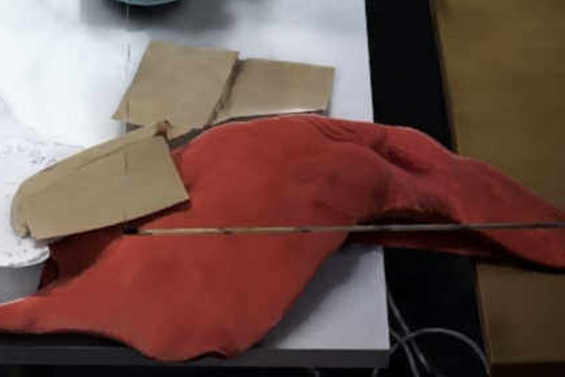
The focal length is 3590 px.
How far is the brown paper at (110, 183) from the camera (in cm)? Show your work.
Real size ≈ 18.2 cm
Edge pixels: (10, 221), (173, 160)
Apparent size = √((173 - 10)² + (221 - 160)²) = 174 px
Distance from the camera = focal length · real size / apparent size = 3590 · 18.2 / 174 = 375.5 cm
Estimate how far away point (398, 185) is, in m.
3.756
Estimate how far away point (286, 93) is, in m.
3.939
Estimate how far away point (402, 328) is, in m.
4.702
